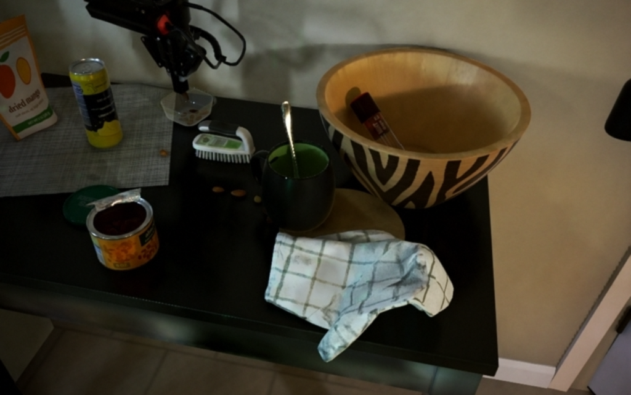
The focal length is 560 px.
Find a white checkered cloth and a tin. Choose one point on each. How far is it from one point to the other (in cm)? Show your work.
White checkered cloth: at (348, 284), depth ≈ 71.7 cm
Tin: at (118, 207), depth ≈ 78.6 cm
Gap across the image ≈ 33.5 cm
Depth gap = 78.6 − 71.7 = 6.9 cm
Straight-line distance = √(gap across the image² + depth gap²) = √(33.5² + 6.9²) = 34.2 cm
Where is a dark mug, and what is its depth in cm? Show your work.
Location: (302, 195)
Edge pixels: (282, 142), (314, 228)
Apparent size = √((314 − 282)² + (228 − 142)²) = 92 px
Real size ≈ 12.9 cm
Distance from the camera = focal length × real size / apparent size = 560 × 12.9 / 92 = 78.5 cm
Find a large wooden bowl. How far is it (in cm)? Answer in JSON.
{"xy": [428, 98], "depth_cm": 95.4}
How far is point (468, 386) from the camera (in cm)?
71.6
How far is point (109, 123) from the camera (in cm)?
93.0
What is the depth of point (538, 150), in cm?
104.2
